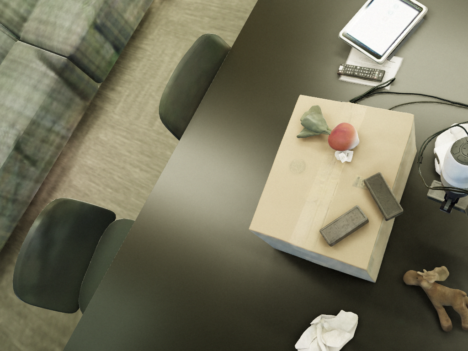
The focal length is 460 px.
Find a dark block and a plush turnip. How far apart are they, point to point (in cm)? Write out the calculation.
Dark block: pixel (344, 226), depth ≈ 124.7 cm
Plush turnip: pixel (346, 134), depth ≈ 129.3 cm
Difference in the image plane ≈ 25.4 cm
Depth difference = 129.3 − 124.7 = 4.6 cm
Distance = √(difference in the image plane² + depth difference²) = √(25.4² + 4.6²) = 25.8 cm
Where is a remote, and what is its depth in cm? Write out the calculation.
Pixel: (346, 68)
Opposite edges: (338, 69), (383, 76)
Size in the image = √((383 − 338)² + (76 − 69)²) = 46 px
Real size ≈ 16.7 cm
Distance = focal length × real size ÷ size in the image = 460 × 16.7 ÷ 46 = 167.0 cm
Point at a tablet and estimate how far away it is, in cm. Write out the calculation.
Pixel: (376, 21)
Opposite edges: (363, 5), (405, 41)
Size in the image = √((405 − 363)² + (41 − 5)²) = 55 px
Real size ≈ 20.7 cm
Distance = focal length × real size ÷ size in the image = 460 × 20.7 ÷ 55 = 173.1 cm
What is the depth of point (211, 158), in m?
1.810
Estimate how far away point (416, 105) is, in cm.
159.5
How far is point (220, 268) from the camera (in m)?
1.643
